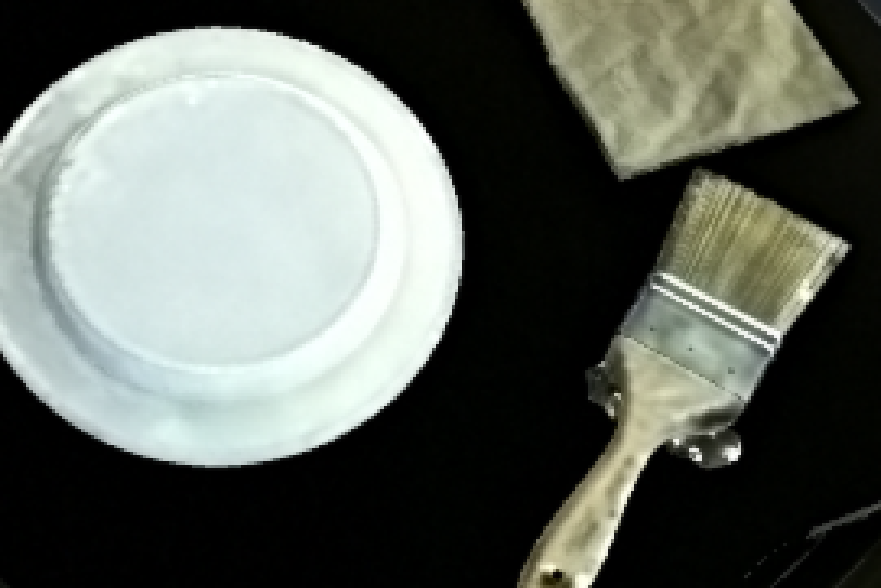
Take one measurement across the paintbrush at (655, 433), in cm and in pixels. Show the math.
Actual size ≈ 5.3 cm
Endpoints: (588, 397), (719, 467)
Size in the image = sqrt((719 - 588)^2 + (467 - 397)^2) = 149 px
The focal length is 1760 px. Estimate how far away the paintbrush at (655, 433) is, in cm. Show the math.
Distance from the camera = focal length * actual size / size in the image = 1760 * 5.3 / 149 = 62.6 cm
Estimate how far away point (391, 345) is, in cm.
66.2
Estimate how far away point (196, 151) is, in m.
0.69
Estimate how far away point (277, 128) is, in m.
0.69
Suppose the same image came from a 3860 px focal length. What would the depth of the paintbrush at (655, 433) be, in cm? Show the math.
Distance from the camera = focal length * actual size / size in the image = 3860 * 5.3 / 149 = 137.3 cm
